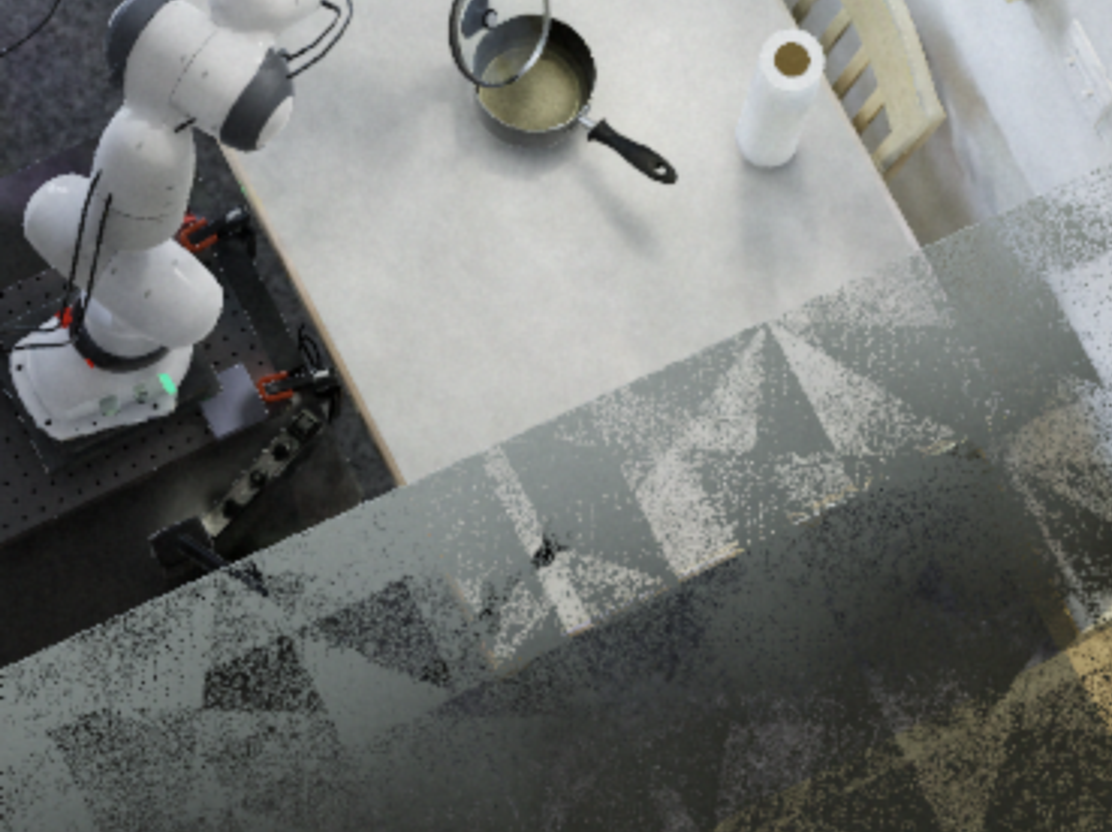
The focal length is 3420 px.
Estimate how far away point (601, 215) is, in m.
4.46
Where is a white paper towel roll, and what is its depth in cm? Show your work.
Pixel: (785, 67)
Endpoints: (747, 87), (810, 108)
Apparent size = √((810 - 747)² + (108 - 87)²) = 66 px
Physical size ≈ 8.4 cm
Depth = focal length × physical size / apparent size = 3420 × 8.4 / 66 = 435.3 cm
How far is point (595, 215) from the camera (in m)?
4.46
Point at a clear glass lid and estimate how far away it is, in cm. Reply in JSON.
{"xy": [519, 10], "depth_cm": 439.3}
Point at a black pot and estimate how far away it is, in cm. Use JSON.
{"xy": [562, 100], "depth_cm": 449.6}
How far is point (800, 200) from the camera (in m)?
4.51
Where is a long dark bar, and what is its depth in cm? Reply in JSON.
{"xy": [287, 441], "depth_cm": 433.3}
